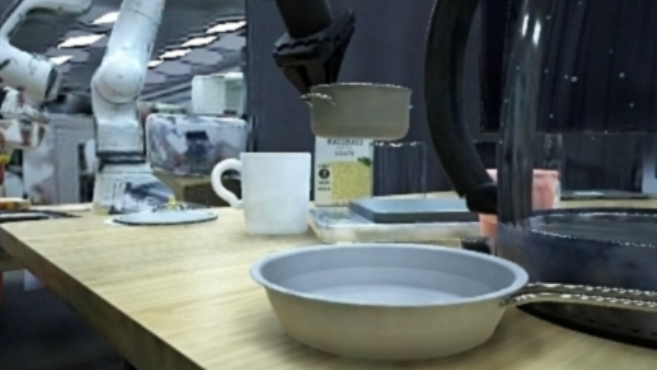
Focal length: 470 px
The camera is separated from the grey pot located at [366, 109] by 49.8 centimeters.
The straight-line distance between the grey lid located at [171, 219] and the grey pot located at [366, 109] is 26.1 centimeters.
Between the grey lid located at [171, 219] and the white mug located at [272, 201], the one more in the foreground is the white mug.
Relative to the camera, the small grey pan located at [336, 283] is deeper than pixel [375, 326] by 9.8 centimeters.
The distance from pixel [366, 124] to the small grey pan located at [336, 283] is 26.8 centimeters.
Pixel [589, 317] is at a depth of 19.5 centimeters.
The scene depth at pixel [490, 165] is 104.4 centimeters.
Along the camera's viewing axis, pixel [263, 85] is 241.9 centimeters out.
